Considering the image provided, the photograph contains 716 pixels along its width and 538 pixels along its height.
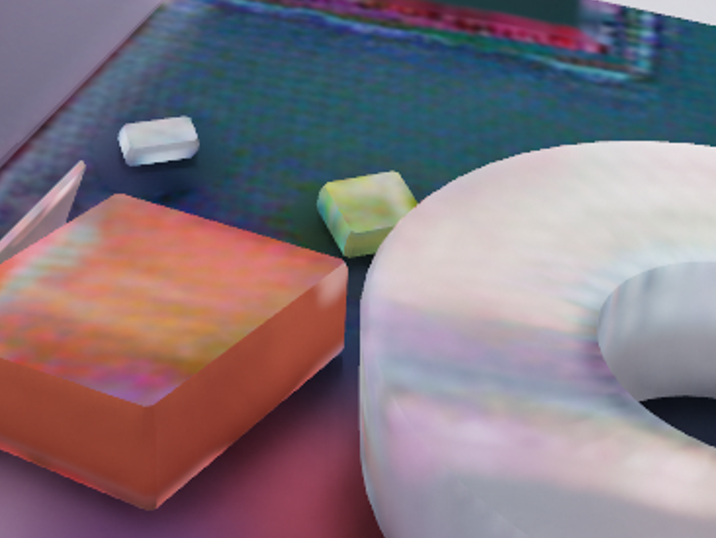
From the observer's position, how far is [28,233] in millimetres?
253

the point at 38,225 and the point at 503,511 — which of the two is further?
the point at 38,225

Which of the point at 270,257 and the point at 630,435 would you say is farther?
the point at 270,257

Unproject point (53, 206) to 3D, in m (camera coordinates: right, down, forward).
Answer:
(-0.043, -0.009, 0.257)

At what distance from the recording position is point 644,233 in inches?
9.75

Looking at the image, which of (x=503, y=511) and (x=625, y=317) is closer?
(x=503, y=511)

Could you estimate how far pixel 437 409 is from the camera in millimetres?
217

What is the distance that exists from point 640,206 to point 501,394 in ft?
0.148

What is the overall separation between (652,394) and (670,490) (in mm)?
51

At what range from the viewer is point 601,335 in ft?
0.790

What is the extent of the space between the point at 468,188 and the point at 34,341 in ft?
0.205

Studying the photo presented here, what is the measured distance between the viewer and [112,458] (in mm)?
231

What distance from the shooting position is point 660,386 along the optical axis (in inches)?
10.22

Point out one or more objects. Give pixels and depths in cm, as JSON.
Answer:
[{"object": "small white block", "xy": [171, 143], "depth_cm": 29.0}, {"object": "small orange box", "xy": [179, 321], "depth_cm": 23.9}]

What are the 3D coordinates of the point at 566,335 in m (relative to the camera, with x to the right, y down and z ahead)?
(0.026, 0.008, 0.230)

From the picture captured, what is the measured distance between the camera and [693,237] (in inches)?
9.76

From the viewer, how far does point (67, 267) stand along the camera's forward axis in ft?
0.812

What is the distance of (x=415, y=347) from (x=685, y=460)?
3.5cm
